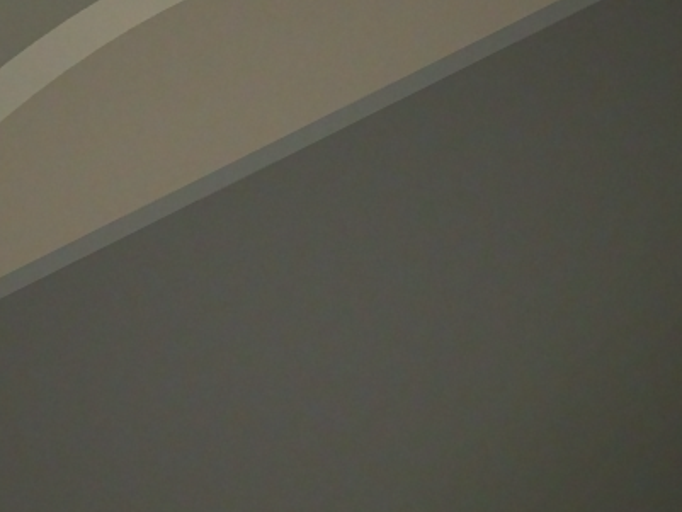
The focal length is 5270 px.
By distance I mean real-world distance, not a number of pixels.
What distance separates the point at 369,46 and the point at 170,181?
42 mm

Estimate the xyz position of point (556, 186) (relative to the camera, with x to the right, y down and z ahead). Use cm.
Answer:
(3.7, -1.2, 90.3)

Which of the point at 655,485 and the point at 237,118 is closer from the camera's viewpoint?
the point at 237,118

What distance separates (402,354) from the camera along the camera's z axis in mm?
910

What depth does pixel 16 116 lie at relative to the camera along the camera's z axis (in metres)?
0.874

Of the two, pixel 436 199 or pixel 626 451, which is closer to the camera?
pixel 436 199

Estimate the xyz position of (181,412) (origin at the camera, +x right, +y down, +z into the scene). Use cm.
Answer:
(-2.7, 2.6, 88.8)

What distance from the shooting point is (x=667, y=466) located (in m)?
0.974

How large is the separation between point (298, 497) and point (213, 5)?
0.303 ft

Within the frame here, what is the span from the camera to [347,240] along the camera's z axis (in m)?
0.882

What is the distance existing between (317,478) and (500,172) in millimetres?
67

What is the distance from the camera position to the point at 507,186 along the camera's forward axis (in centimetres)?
89.5

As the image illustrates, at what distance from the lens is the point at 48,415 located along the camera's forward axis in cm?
87.0

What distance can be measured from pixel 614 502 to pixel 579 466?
0.017 meters

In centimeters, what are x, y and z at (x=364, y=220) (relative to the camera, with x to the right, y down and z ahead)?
(0.4, -0.6, 88.1)

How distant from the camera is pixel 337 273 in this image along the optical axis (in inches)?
34.88

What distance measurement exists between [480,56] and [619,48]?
0.097 feet

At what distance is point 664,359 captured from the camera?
3.123ft

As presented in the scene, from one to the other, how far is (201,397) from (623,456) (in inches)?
4.26

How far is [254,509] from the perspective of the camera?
0.916m
